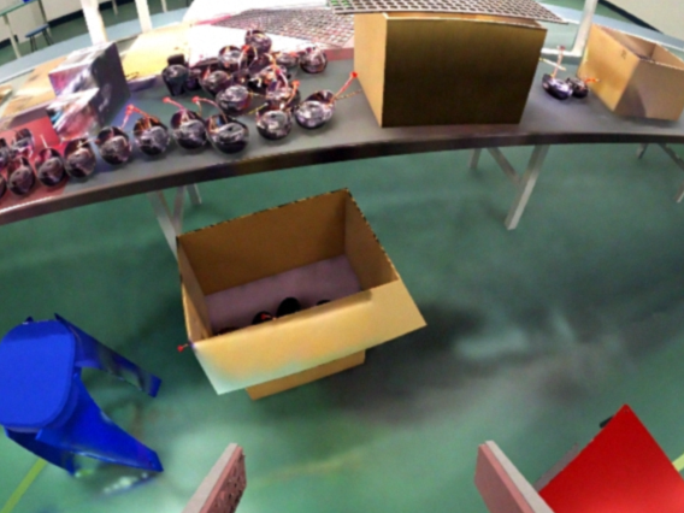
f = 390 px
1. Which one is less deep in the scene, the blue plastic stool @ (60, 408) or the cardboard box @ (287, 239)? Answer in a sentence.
Between the blue plastic stool @ (60, 408) and the cardboard box @ (287, 239), the one closer to the camera is the blue plastic stool.
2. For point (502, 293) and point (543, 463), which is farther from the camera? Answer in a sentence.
Out of point (502, 293) and point (543, 463), the one further from the camera is point (502, 293).
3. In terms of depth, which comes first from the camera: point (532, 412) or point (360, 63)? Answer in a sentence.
Of point (532, 412) and point (360, 63), the camera is closer to point (360, 63).
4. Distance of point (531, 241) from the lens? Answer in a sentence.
The camera is separated from point (531, 241) by 158.0 cm.
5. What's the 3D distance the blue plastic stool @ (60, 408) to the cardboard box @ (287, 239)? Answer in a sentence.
The direct distance between the blue plastic stool @ (60, 408) and the cardboard box @ (287, 239) works out to 71.9 cm.
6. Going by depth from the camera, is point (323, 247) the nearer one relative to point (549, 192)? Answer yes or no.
yes
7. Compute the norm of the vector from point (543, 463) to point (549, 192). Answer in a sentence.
A straight line from point (543, 463) to point (549, 192) would be 132.5 cm long.
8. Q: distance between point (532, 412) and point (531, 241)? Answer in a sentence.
The vector from point (532, 412) to point (531, 241) has a length of 76.9 cm.
